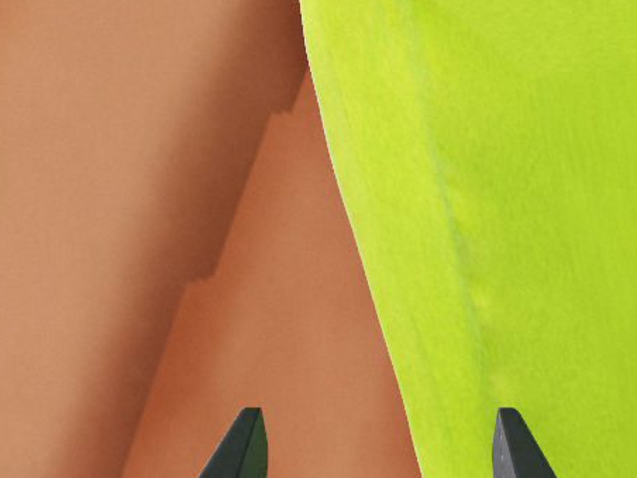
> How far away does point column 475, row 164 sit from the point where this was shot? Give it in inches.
6.4
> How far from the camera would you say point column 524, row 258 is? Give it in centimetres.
16.4
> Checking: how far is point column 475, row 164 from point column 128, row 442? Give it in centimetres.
11.2
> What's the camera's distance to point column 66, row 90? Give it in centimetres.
18.5
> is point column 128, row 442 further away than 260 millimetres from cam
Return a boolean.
false
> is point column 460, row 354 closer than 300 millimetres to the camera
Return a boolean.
true
